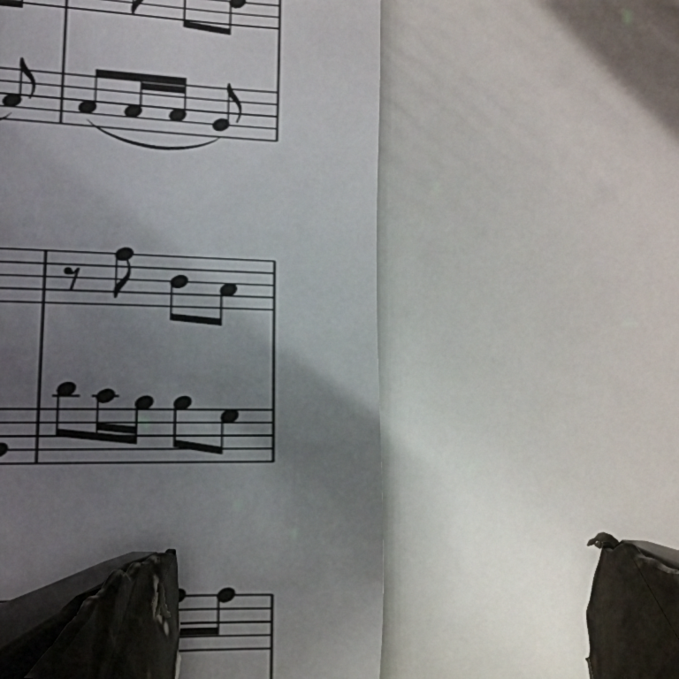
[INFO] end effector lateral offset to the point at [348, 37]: 0.3cm left
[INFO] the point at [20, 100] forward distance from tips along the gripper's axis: 4.0cm
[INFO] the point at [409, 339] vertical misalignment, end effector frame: 1.5cm up
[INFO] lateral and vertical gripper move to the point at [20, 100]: 4.6cm left; 4.9cm up
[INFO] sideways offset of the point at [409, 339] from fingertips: 0.6cm right
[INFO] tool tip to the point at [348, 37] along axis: 5.2cm
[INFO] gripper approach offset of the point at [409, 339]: 4.3cm
